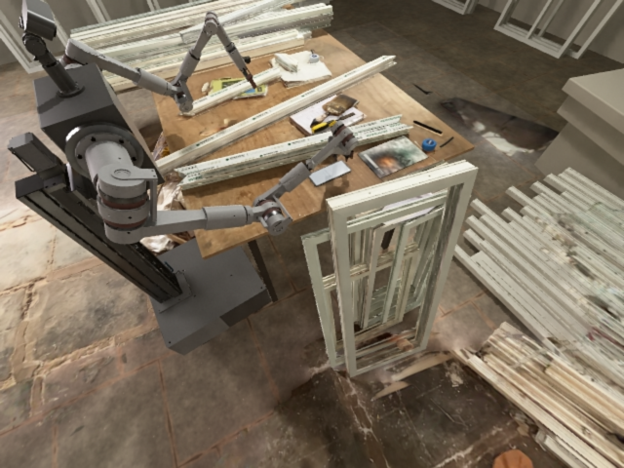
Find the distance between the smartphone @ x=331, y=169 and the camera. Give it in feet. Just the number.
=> 4.0
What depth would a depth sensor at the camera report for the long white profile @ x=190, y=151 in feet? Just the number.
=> 4.2
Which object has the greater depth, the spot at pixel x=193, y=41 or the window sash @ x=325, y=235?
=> spot at pixel x=193, y=41
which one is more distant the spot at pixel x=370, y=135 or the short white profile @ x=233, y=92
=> short white profile @ x=233, y=92
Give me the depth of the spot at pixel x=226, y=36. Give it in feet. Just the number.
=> 3.9
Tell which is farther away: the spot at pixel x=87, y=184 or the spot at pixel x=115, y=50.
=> spot at pixel x=115, y=50
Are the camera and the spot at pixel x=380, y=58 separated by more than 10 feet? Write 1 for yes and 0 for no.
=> 0
